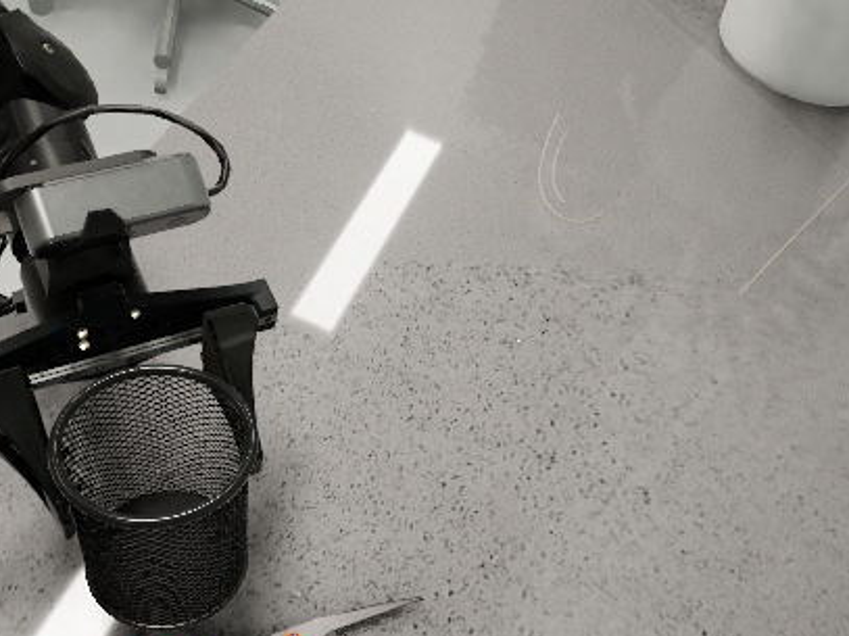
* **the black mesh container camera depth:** 44 cm
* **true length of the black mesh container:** 13 cm
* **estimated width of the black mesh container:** 8 cm
